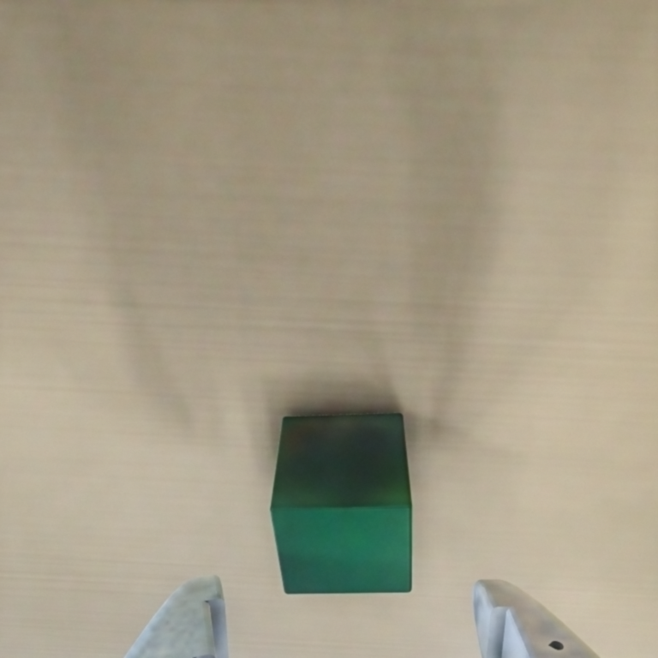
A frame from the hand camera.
The front-to-back separation from the surface at (276, 127) back to the surface at (148, 451) is 3.3 cm.
The front-to-back separation from the surface at (165, 298) back to the surface at (235, 539) is 3.0 cm.
The front-to-back separation from the green cube seen at (360, 499) back to the surface at (278, 580) is 4.3 cm.
Along the camera's viewing axis, the surface at (417, 367) is 10.3 cm out.
The depth of the surface at (636, 250) is 9.0 cm.
The distance from the surface at (165, 298) to the green cube seen at (360, 499) is 4.1 cm.
